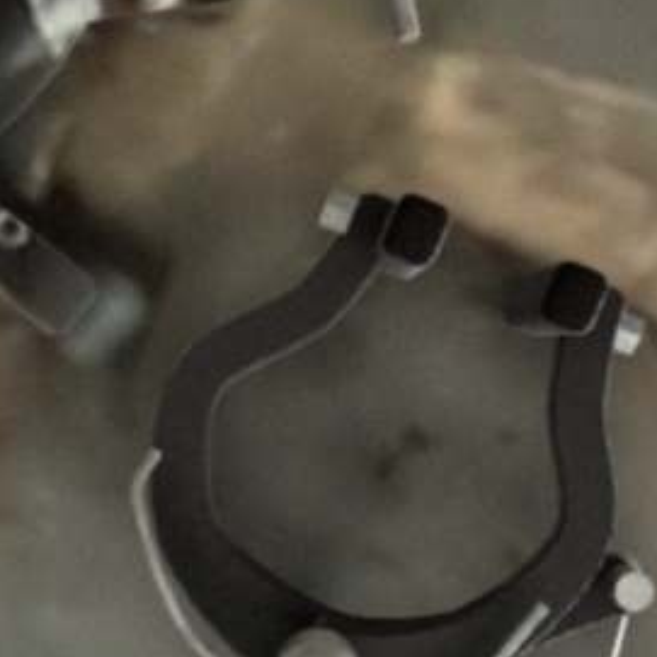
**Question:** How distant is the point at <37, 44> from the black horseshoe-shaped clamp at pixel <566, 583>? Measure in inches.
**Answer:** Approximately 6.0 inches.

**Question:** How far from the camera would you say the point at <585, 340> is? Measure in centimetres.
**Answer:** Approximately 20.4 centimetres.

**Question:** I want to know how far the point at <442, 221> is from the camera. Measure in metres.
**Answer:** Approximately 0.192 metres.

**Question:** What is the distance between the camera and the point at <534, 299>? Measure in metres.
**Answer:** Approximately 0.201 metres.

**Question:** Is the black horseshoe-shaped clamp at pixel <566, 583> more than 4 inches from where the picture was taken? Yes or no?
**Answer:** Yes.

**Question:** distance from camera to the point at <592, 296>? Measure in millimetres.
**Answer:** Approximately 191 millimetres.

